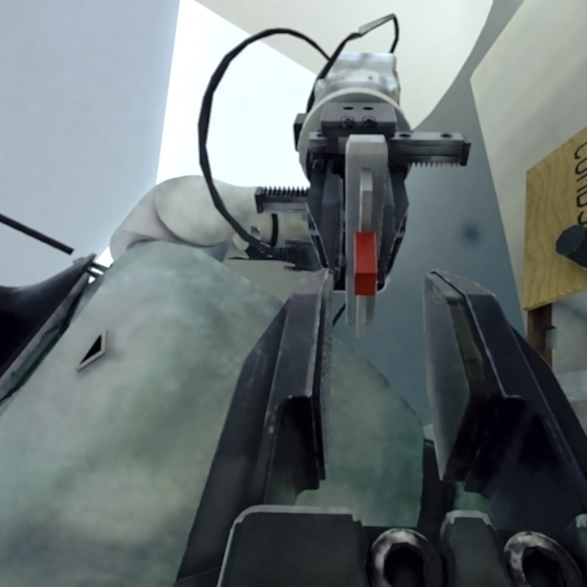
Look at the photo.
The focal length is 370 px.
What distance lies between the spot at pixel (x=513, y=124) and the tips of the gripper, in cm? approx. 41.2 centimetres
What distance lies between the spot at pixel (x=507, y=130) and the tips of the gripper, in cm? approx. 41.6 centimetres
